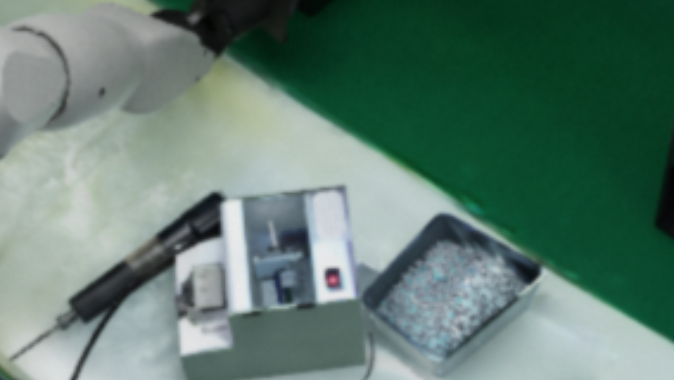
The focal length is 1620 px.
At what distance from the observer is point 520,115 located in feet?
5.95

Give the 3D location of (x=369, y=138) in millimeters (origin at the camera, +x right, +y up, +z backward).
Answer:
(36, 57, -1809)

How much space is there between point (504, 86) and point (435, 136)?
104mm

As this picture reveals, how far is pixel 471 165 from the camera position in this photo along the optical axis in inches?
70.15

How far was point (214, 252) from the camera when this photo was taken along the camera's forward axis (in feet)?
5.30

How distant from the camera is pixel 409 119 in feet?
5.97

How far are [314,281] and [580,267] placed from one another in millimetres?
336

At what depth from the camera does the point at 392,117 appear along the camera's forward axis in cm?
182.3

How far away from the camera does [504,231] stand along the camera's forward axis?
173.3 cm

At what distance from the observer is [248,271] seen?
60.00 inches

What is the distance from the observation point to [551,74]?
184.2 cm

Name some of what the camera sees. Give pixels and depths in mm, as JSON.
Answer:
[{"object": "grey screw feeder", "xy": [245, 260], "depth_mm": 1531}]

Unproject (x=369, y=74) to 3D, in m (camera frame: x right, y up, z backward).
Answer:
(0.037, 0.132, -1.857)
